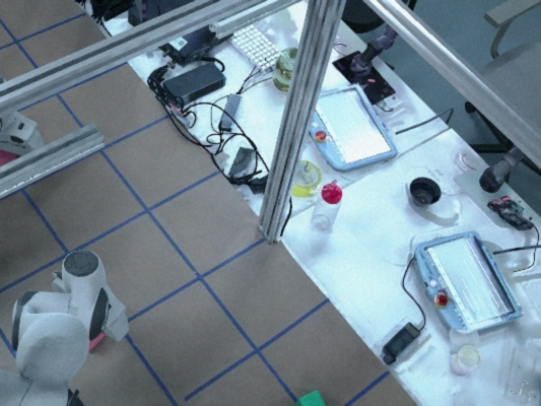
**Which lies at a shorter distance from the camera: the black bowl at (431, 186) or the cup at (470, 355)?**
The cup

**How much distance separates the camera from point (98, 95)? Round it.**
226 centimeters

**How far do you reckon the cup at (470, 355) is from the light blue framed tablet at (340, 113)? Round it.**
85 centimeters

